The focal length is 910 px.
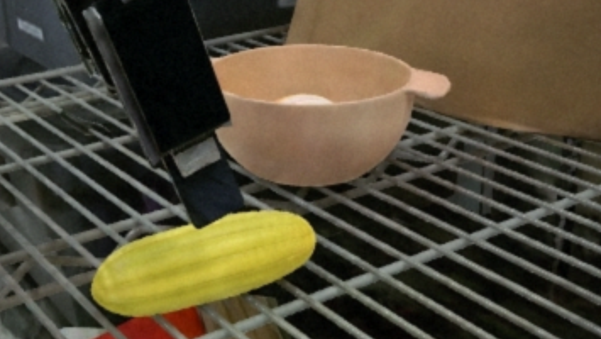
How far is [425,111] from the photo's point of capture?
629 mm

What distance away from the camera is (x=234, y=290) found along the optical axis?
39.0 centimetres

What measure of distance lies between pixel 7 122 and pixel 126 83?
353mm

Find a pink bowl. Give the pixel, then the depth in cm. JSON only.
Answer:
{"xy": [297, 144], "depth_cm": 47.5}

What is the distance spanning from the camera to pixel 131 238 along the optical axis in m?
0.472

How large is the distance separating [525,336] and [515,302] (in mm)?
71

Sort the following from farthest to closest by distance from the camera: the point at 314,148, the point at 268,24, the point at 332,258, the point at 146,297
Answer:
the point at 332,258
the point at 268,24
the point at 314,148
the point at 146,297

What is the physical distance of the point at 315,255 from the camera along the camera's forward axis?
1113mm

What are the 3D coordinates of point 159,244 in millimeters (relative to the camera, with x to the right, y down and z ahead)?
(-59, 32, 378)

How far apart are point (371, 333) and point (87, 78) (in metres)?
0.396

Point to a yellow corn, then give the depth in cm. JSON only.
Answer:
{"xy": [270, 246], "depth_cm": 38.9}

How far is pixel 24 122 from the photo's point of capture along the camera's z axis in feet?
3.238

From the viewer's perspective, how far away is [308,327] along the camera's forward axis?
98.0cm

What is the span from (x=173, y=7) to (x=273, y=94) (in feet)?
0.996

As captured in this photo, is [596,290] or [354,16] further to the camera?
[596,290]

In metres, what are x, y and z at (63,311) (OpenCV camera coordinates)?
(-0.284, 0.170, 1.076)

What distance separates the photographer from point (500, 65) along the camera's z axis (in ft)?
1.941

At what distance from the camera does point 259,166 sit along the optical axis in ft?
1.629

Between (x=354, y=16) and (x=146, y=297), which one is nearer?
(x=146, y=297)
